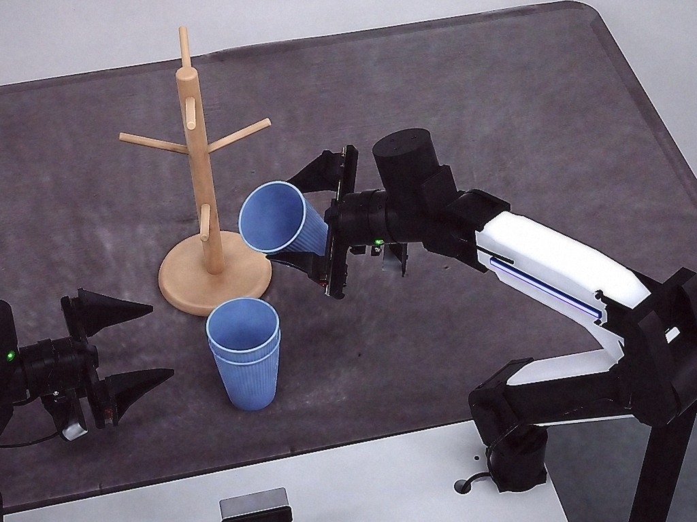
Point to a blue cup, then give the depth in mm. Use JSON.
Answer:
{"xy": [259, 380], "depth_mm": 1464}

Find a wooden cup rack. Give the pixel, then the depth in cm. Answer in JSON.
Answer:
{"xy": [205, 278], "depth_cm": 164.9}

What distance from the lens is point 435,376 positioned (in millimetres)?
1544

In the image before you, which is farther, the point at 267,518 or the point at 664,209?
the point at 664,209

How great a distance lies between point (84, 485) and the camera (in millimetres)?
1450

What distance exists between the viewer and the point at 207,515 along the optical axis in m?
1.421

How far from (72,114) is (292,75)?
1.103 feet

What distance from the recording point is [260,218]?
56.20 inches

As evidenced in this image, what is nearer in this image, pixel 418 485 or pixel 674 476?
pixel 418 485

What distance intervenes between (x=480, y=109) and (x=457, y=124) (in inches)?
1.90

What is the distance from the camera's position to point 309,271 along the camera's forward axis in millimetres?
1331

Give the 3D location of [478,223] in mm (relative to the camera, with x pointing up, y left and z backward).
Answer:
(36, -125, -1221)

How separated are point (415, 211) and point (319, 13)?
2.575 ft

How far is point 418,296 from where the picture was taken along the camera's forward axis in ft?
5.360

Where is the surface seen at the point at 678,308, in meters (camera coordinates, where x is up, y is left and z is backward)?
(-0.043, -0.298, -1.151)

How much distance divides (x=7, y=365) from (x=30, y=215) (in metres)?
0.458

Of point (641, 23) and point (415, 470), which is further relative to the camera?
point (641, 23)

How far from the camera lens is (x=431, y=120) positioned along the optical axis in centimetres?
187.0

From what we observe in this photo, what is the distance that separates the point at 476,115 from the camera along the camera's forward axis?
6.151 feet
